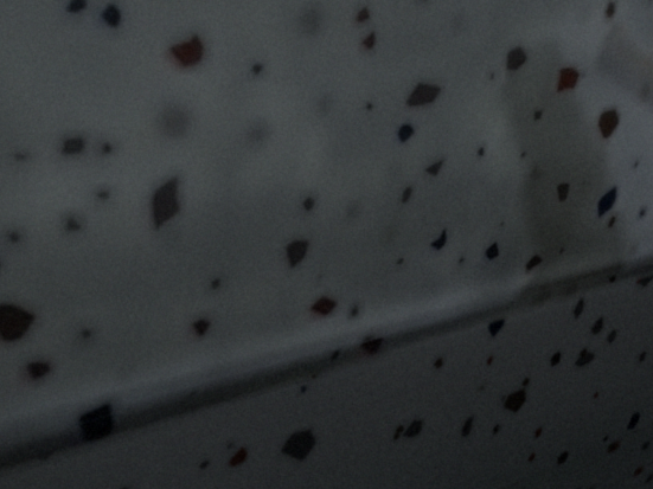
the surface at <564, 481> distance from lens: 0.666 metres
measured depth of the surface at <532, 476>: 0.634 metres
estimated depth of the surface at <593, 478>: 0.693 metres
